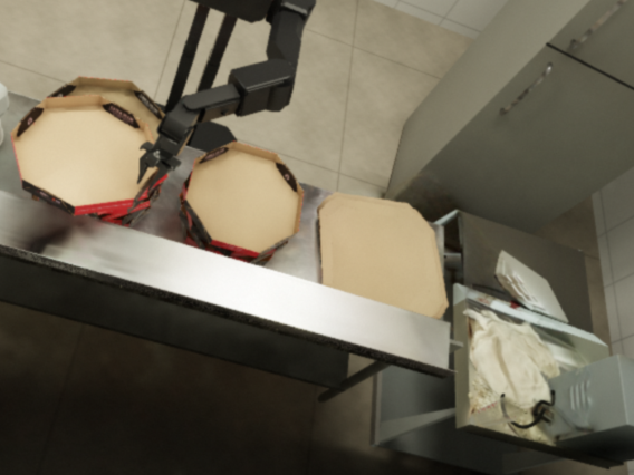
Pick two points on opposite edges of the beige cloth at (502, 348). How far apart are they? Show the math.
Real size: about 39.4 cm
Edges: (477, 312), (540, 401)
Apparent size = sqrt((540 - 477)^2 + (401 - 312)^2) = 109 px
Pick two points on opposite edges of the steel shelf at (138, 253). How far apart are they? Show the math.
Real size: about 17.6 cm
Edges: (128, 292), (145, 232)
Apparent size = sqrt((145 - 128)^2 + (292 - 232)^2) = 62 px
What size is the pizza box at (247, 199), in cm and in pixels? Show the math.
Real size: about 36.3 cm
Edges: (188, 183), (300, 215)
Apparent size = sqrt((300 - 188)^2 + (215 - 183)^2) = 116 px
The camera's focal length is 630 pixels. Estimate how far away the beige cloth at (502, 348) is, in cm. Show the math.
Distance from the camera = focal length * real size / apparent size = 630 * 39.4 / 109 = 227.7 cm
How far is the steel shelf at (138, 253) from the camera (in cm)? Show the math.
Distance from the camera = focal length * real size / apparent size = 630 * 17.6 / 62 = 178.8 cm
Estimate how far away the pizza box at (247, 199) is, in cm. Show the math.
Distance from the camera = focal length * real size / apparent size = 630 * 36.3 / 116 = 197.1 cm
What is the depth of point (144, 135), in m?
1.745
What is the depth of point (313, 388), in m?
2.860
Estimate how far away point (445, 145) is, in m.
2.916
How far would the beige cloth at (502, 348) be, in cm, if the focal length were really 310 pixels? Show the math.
Distance from the camera = focal length * real size / apparent size = 310 * 39.4 / 109 = 112.1 cm
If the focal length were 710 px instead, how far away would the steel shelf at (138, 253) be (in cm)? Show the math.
Distance from the camera = focal length * real size / apparent size = 710 * 17.6 / 62 = 201.5 cm
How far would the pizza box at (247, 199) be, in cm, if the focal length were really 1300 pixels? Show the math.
Distance from the camera = focal length * real size / apparent size = 1300 * 36.3 / 116 = 406.8 cm
